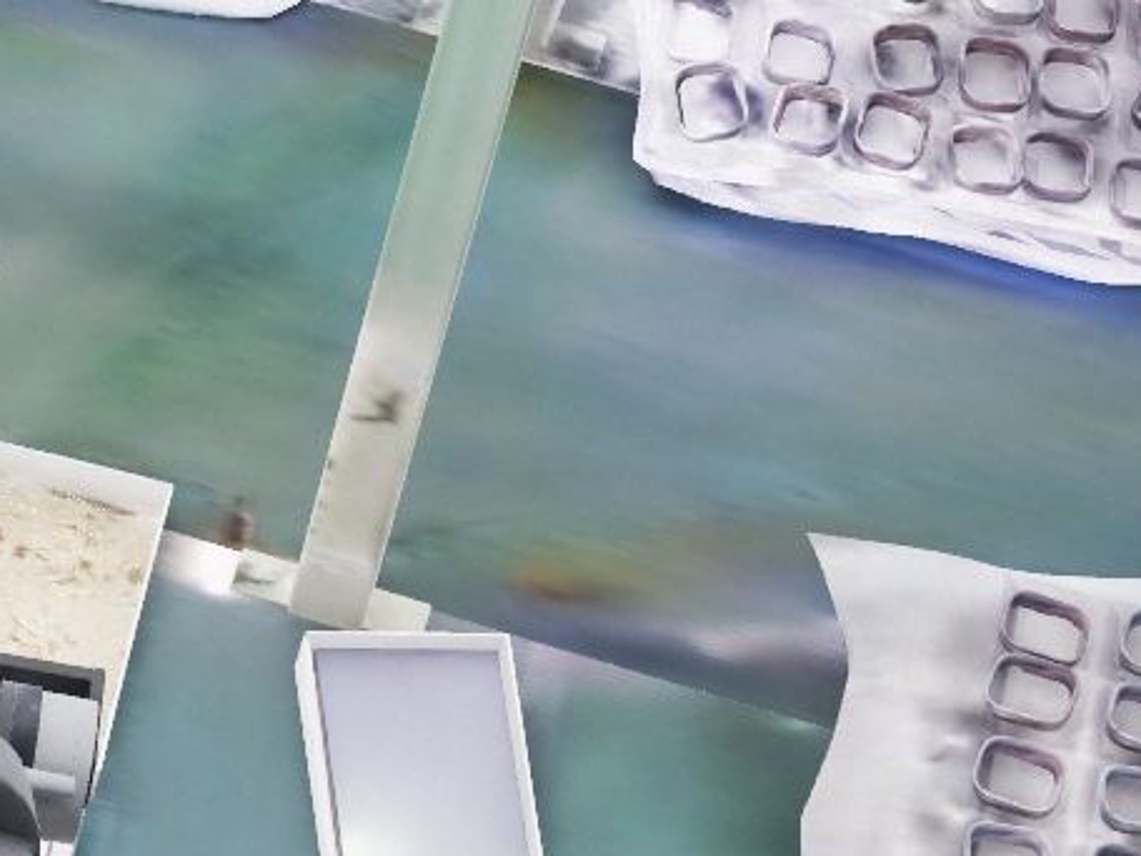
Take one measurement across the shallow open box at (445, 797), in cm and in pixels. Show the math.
Actual size ≈ 12.1 cm
Edges: (315, 815), (532, 786)
Apparent size = √((532 - 315)² + (815 - 786)²) = 219 px
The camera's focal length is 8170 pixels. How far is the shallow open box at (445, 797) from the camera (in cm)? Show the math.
Distance from the camera = focal length · actual size / apparent size = 8170 · 12.1 / 219 = 451.4 cm
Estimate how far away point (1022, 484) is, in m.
4.673
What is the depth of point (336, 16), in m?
4.815
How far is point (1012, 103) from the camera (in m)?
4.788
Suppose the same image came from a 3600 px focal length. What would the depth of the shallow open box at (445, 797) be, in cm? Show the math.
Distance from the camera = focal length · actual size / apparent size = 3600 · 12.1 / 219 = 198.9 cm
